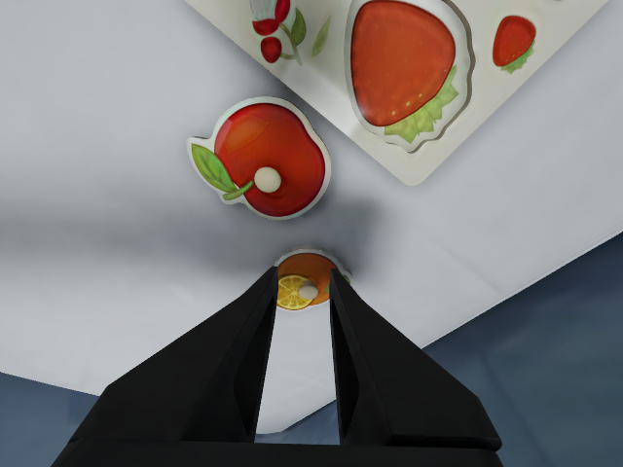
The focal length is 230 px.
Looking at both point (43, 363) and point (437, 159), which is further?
point (43, 363)

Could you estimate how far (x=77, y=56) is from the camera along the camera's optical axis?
0.097 metres

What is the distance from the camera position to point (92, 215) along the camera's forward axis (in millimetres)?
138

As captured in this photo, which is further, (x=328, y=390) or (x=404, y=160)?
(x=328, y=390)

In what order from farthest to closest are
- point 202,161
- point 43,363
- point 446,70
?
point 43,363
point 202,161
point 446,70

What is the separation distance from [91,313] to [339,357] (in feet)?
0.710

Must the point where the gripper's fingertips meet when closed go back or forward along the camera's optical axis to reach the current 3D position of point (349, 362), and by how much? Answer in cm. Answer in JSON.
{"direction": "back", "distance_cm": 2.6}

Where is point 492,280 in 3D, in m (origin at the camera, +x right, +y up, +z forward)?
(0.130, -0.034, 0.164)

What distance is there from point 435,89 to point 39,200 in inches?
8.69

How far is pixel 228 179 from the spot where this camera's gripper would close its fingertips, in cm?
6.5

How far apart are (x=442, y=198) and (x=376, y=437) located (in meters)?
0.122

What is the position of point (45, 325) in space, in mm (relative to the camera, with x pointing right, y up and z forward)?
(-231, -80, 197)

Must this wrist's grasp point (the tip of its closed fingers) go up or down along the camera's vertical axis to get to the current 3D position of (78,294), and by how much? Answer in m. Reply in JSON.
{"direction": "down", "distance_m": 0.025}

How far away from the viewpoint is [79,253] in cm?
15.4

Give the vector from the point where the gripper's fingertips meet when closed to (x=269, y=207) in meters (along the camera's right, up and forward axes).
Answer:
(-0.020, 0.037, 0.013)

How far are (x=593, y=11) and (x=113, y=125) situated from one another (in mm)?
203

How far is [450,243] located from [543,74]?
0.297ft

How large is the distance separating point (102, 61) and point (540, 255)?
264 mm

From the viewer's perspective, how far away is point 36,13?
89mm

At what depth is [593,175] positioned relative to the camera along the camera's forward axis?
0.122 m

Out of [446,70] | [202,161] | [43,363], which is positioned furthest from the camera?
[43,363]

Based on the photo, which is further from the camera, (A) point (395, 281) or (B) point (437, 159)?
(A) point (395, 281)

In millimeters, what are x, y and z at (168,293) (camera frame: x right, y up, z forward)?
(-109, -46, 174)

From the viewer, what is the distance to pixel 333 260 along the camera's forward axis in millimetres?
150

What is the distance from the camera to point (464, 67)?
0.095 metres

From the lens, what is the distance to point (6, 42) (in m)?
0.094

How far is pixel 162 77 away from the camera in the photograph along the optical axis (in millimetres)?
100
